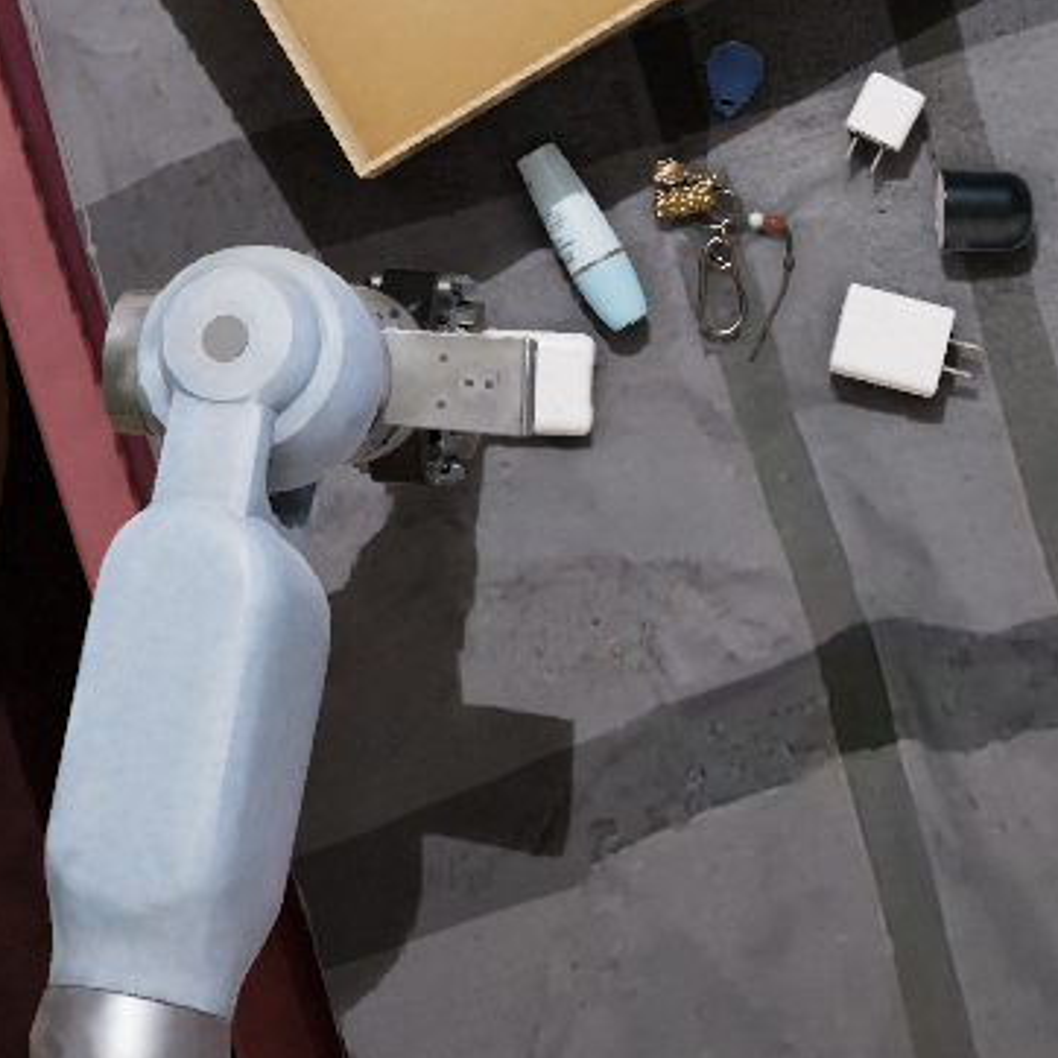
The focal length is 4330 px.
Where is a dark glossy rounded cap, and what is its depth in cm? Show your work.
Pixel: (986, 203)
Edges: (935, 210), (1033, 210)
Size in the image = 1033 - 935 = 98 px
Real size: about 4.4 cm
Distance = focal length * real size / size in the image = 4330 * 4.4 / 98 = 194.4 cm
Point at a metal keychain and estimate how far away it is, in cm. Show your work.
Pixel: (691, 197)
Edges: (680, 164), (745, 318)
Size in the image = sqrt((745 - 680)^2 + (318 - 164)^2) = 167 px
Real size: about 7.6 cm
Distance = focal length * real size / size in the image = 4330 * 7.6 / 167 = 197.1 cm
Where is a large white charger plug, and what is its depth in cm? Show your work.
Pixel: (919, 331)
Edges: (896, 388), (919, 301)
Size in the image = sqrt((919 - 896)^2 + (388 - 301)^2) = 90 px
Real size: about 4.0 cm
Distance = focal length * real size / size in the image = 4330 * 4.0 / 90 = 192.4 cm
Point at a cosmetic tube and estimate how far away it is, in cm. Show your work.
Pixel: (545, 165)
Edges: (534, 152), (631, 321)
Size in the image = sqrt((631 - 534)^2 + (321 - 152)^2) = 195 px
Real size: about 8.8 cm
Distance = focal length * real size / size in the image = 4330 * 8.8 / 195 = 195.4 cm
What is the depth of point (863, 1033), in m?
1.911
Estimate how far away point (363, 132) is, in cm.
199.6
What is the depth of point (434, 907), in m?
1.941
